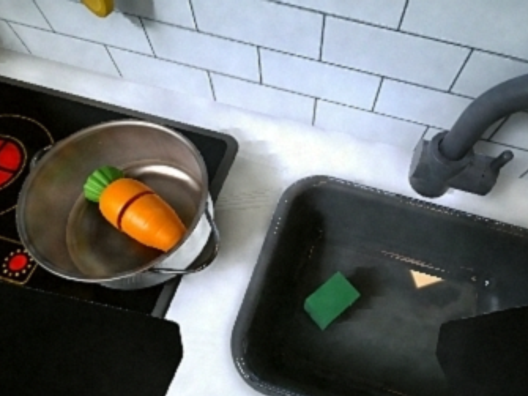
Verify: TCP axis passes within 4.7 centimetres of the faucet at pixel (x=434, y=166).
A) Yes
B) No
B
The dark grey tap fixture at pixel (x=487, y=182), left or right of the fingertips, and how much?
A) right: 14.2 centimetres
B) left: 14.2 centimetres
A
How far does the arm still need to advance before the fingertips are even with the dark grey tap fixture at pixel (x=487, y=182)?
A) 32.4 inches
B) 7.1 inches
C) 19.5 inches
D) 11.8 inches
B
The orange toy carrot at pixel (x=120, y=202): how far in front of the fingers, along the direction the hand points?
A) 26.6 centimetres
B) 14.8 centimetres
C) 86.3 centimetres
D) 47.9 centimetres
B
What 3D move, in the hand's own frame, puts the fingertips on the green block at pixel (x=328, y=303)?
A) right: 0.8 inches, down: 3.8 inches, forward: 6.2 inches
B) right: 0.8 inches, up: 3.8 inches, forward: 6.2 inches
A
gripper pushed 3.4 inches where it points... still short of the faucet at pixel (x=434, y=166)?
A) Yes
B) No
A
